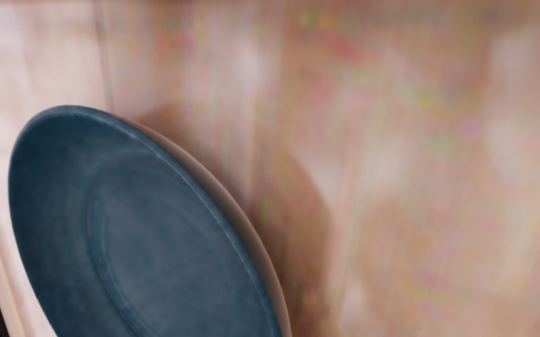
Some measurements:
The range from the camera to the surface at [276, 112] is 0.116 metres.
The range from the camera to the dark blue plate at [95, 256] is 0.206 metres.
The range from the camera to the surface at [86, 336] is 0.206 metres.
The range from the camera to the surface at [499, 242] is 0.086 metres.
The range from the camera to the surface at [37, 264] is 0.201 metres.
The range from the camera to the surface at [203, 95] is 0.132 metres.
